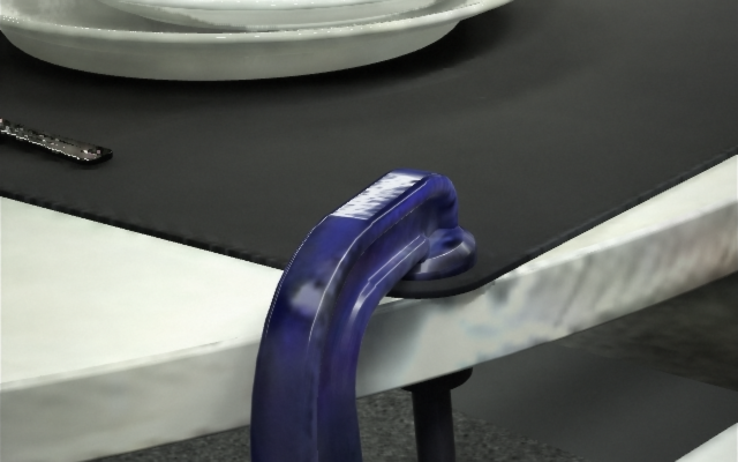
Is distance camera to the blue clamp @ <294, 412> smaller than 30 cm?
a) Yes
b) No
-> b) No
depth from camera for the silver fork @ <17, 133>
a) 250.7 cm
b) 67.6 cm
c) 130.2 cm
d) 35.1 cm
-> b) 67.6 cm
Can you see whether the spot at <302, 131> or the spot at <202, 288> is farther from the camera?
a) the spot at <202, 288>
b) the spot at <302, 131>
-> b) the spot at <302, 131>
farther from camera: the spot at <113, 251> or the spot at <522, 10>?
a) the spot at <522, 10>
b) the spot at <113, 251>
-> a) the spot at <522, 10>
